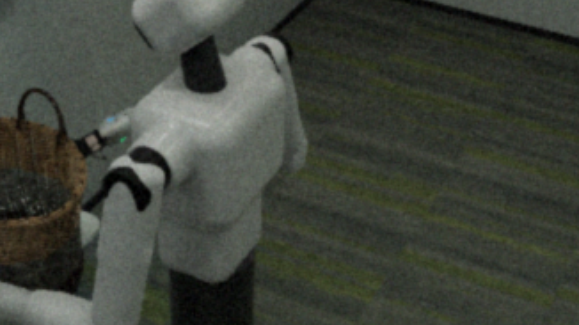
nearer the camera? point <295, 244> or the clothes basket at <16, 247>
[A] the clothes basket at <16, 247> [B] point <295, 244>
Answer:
[A]
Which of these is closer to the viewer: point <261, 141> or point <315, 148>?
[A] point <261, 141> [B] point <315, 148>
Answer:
[A]
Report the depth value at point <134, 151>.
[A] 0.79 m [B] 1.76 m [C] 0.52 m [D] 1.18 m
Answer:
[B]
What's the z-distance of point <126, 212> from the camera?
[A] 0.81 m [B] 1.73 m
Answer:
[B]
